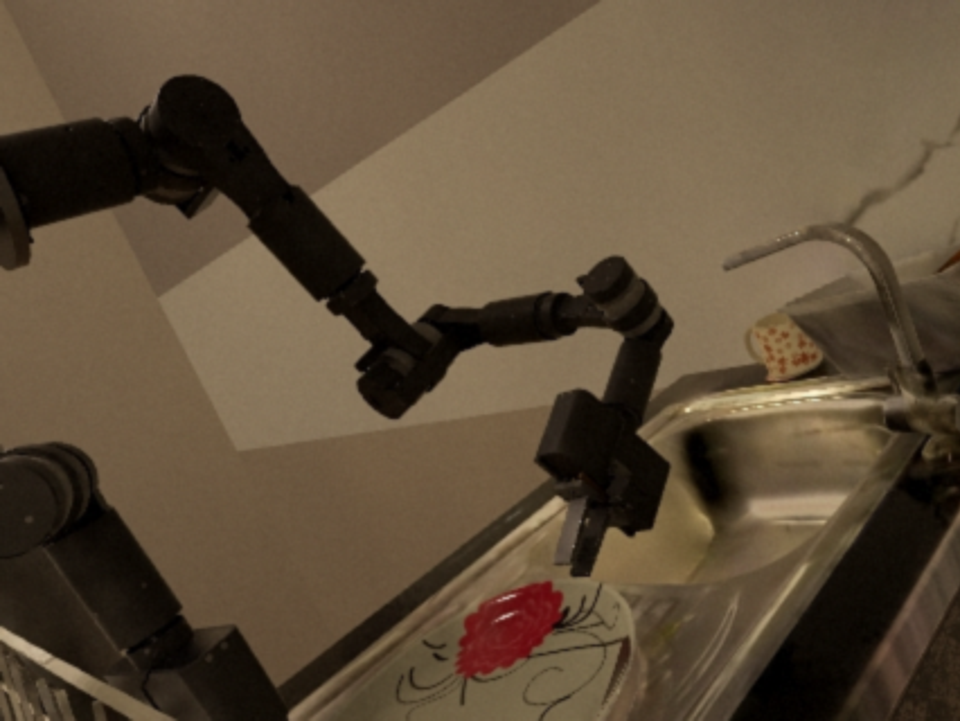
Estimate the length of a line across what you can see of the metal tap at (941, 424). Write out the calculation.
Physical span ≈ 9.8 cm
Edge pixels: (918, 360), (956, 463)
Apparent span = √((956 - 918)² + (463 - 360)²) = 110 px
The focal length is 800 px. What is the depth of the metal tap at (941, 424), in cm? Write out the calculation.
Depth = focal length × physical span / apparent span = 800 × 9.8 / 110 = 71.3 cm
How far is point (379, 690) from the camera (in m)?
0.715
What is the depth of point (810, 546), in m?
0.694
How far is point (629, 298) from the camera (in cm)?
83.5
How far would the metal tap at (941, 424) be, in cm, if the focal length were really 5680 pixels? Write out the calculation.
Depth = focal length × physical span / apparent span = 5680 × 9.8 / 110 = 506.0 cm
